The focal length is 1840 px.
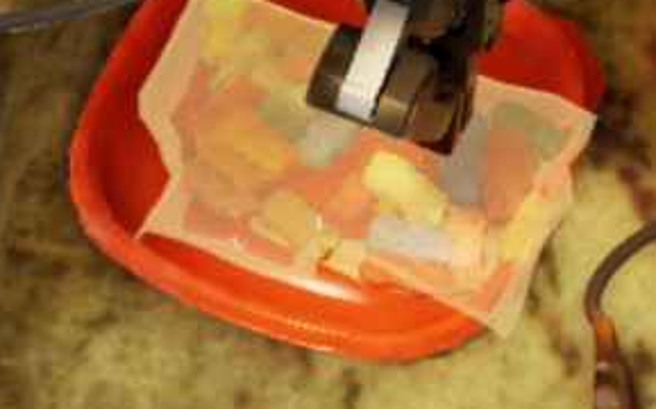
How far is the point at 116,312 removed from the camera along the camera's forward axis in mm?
590

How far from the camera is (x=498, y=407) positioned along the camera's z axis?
0.574 m

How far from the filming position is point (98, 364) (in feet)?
1.903

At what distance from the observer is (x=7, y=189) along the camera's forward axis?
613mm

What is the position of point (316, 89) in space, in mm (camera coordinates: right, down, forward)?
(-3, -29, 467)

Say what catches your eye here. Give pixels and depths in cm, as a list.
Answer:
- clear bag [287, 180]: 59.0 cm

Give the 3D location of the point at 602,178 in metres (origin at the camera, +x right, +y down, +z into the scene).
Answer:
(0.093, -0.009, 0.619)

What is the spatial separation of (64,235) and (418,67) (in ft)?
0.597

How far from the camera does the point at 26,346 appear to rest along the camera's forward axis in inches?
22.95

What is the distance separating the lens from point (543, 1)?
0.658m

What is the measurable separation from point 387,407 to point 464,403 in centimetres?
2.4

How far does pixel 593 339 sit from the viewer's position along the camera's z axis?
1.904 feet

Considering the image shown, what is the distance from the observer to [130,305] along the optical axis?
591mm
